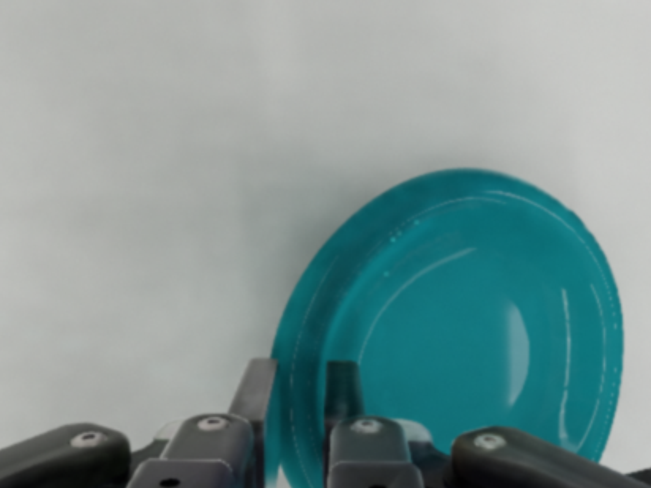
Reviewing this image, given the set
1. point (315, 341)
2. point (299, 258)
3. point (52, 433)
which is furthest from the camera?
point (299, 258)

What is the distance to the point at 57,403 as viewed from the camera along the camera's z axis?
0.649 feet

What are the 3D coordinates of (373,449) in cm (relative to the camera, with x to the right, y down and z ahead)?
(0.7, 3.0, 12.1)

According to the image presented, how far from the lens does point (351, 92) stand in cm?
21.6

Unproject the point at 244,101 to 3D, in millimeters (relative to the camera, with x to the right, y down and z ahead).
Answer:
(-20, -35, 205)

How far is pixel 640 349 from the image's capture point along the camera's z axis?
27.1 cm

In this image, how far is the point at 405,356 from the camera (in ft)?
0.640

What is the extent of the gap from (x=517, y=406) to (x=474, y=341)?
0.024 meters

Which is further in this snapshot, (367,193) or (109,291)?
(367,193)

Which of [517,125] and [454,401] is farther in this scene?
[517,125]

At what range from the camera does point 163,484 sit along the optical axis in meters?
0.101

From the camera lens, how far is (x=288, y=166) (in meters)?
0.212

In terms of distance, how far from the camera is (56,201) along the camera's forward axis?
0.191 meters

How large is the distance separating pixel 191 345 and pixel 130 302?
19 mm

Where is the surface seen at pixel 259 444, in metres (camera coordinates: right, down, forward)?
(-0.011, 0.033, 0.139)

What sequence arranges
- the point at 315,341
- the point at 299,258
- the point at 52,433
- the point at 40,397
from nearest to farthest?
the point at 52,433 < the point at 315,341 < the point at 40,397 < the point at 299,258

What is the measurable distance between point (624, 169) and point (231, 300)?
0.432 feet

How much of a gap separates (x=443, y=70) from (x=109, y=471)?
0.481ft

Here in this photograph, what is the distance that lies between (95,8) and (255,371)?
91mm

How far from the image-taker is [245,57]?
0.204 metres

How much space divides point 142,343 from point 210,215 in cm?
3.5

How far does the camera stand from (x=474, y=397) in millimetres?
207

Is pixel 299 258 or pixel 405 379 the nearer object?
pixel 405 379
